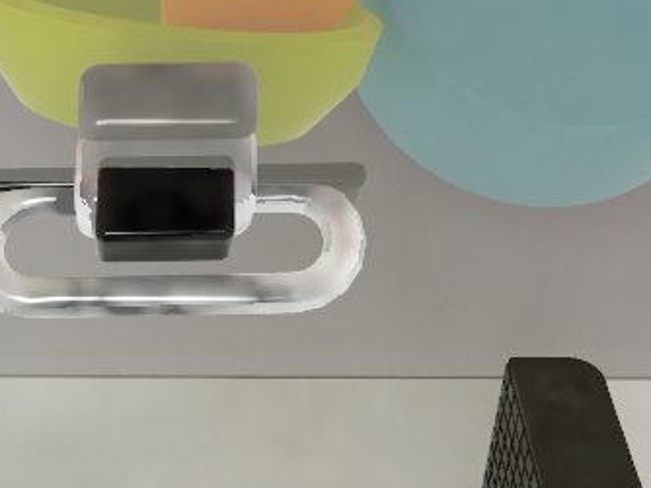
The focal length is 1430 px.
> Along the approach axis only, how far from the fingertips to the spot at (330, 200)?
1.8cm.
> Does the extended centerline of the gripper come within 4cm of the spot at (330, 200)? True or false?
True.
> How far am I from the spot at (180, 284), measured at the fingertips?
1.5cm.
